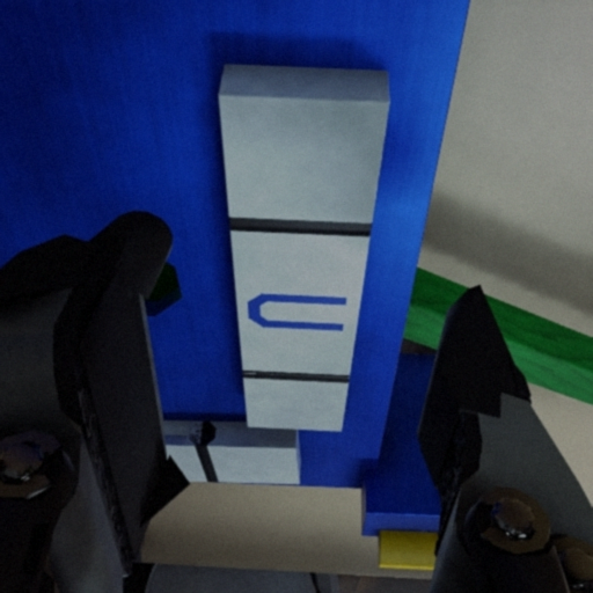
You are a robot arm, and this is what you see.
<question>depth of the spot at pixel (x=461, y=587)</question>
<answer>approx. 8.8 centimetres</answer>
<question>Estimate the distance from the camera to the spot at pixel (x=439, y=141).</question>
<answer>approx. 12.7 centimetres</answer>
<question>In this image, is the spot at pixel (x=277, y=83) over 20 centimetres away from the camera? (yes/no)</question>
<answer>no</answer>
